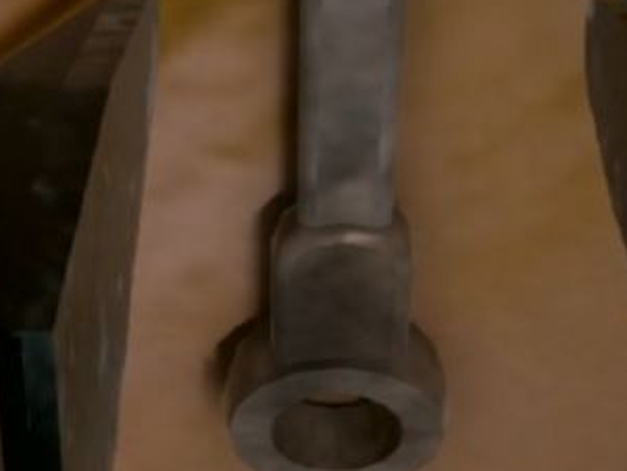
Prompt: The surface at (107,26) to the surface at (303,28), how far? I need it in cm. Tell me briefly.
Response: Around 6.1cm, point to point.

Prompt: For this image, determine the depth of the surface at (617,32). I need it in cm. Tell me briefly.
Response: About 12.4cm from the camera.

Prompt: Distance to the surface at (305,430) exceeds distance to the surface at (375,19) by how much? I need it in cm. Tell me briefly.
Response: Around 5.6cm deeper.

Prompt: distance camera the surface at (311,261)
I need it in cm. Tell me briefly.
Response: I'd estimate 19.9cm.

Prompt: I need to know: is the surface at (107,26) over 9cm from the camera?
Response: Yep

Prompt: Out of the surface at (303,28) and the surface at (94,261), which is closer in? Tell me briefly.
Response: The surface at (94,261), I think.

